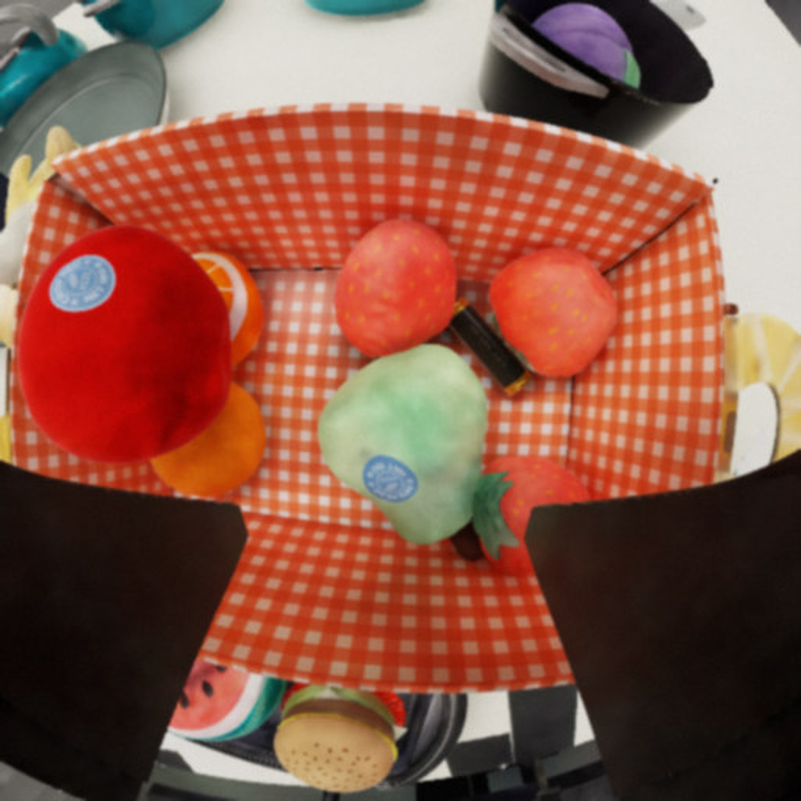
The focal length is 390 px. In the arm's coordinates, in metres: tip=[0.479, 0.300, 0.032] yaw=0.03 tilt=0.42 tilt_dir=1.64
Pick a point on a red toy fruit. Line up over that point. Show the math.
Red toy fruit: pixel (402, 285)
Where the gripper would land: (390, 483)
Offset right in the image ≈ 0.004 m
Offset up in the image ≈ 0.071 m
Image right, in the arm's axes = (cos(yaw), sin(yaw)) = (cos(0.03), sin(0.03)) = (1.000, 0.030)
Image up, in the arm's axes = (-sin(yaw), cos(yaw)) = (-0.030, 1.000)
Move = offset right × image right + offset up × image up = 0.004 × (1.000, 0.030) + 0.071 × (-0.030, 1.000) = (0.002, 0.071) m
Goal = tip + move = (0.479, 0.300) + (0.002, 0.071) = (0.481, 0.371) m
Distance to move = √(0.002² + 0.071²) = 0.071 m
Already lined up (within 0.02 m)? 0.071 ≥ 0.02, so no
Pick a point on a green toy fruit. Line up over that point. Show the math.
Green toy fruit: pixel (379, 427)
Where the gripper would land: (390, 483)
Offset right in the image ≈ -0.003 m
Offset up in the image ≈ 0.021 m
Image right, in the arm's axes = (cos(yaw), sin(yaw)) = (cos(0.03), sin(0.03)) = (1.000, 0.030)
Image up, in the arm's axes = (-sin(yaw), cos(yaw)) = (-0.030, 1.000)
Move = offset right × image right + offset up × image up = -0.003 × (1.000, 0.030) + 0.021 × (-0.030, 1.000) = (-0.004, 0.021) m
Goal = tip + move = (0.479, 0.300) + (-0.004, 0.021) = (0.475, 0.321) m
Distance to move = √((-0.004)² + 0.021²) = 0.021 m
Already lined up (within 0.02 m)? 0.021 ≥ 0.02, so no
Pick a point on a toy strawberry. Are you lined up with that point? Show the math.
Toy strawberry: pixel (567, 323)
Where the gripper would land: (390, 483)
Offset right in the image ≈ 0.067 m
Offset up in the image ≈ 0.059 m
Image right, in the arm's axes = (cos(yaw), sin(yaw)) = (cos(0.03), sin(0.03)) = (1.000, 0.030)
Image up, in the arm's axes = (-sin(yaw), cos(yaw)) = (-0.030, 1.000)
Move = offset right × image right + offset up × image up = 0.067 × (1.000, 0.030) + 0.059 × (-0.030, 1.000) = (0.065, 0.061) m
Goal = tip + move = (0.479, 0.300) + (0.065, 0.061) = (0.544, 0.361) m
Distance to move = √(0.065² + 0.061²) = 0.089 m
Lined up (within 0.02 m)? 0.089 ≥ 0.02, so no
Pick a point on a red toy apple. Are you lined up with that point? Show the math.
Red toy apple: pixel (99, 302)
Where the gripper would land: (390, 483)
Offset right in the image ≈ -0.077 m
Offset up in the image ≈ 0.058 m
Image right, in the arm's axes = (cos(yaw), sin(yaw)) = (cos(0.03), sin(0.03)) = (1.000, 0.030)
Image up, in the arm's axes = (-sin(yaw), cos(yaw)) = (-0.030, 1.000)
Move = offset right × image right + offset up × image up = -0.077 × (1.000, 0.030) + 0.058 × (-0.030, 1.000) = (-0.079, 0.056) m
Goal = tip + move = (0.479, 0.300) + (-0.079, 0.056) = (0.400, 0.356) m
Distance to move = √((-0.079)² + 0.056²) = 0.097 m
Lined up (within 0.02 m)? 0.097 ≥ 0.02, so no
